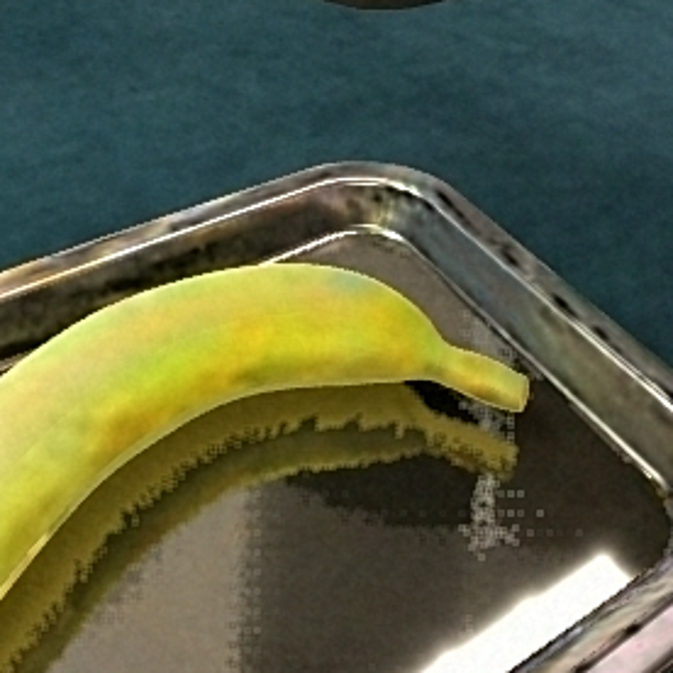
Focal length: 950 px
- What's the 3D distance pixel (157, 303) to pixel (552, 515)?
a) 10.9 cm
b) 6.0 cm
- a
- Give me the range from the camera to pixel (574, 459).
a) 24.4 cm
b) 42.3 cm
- a
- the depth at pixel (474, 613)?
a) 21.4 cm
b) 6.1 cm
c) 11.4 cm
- a
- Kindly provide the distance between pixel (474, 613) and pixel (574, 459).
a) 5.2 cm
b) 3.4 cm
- a
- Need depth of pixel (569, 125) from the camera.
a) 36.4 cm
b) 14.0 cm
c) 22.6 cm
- a
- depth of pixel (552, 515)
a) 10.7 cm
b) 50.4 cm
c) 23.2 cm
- c
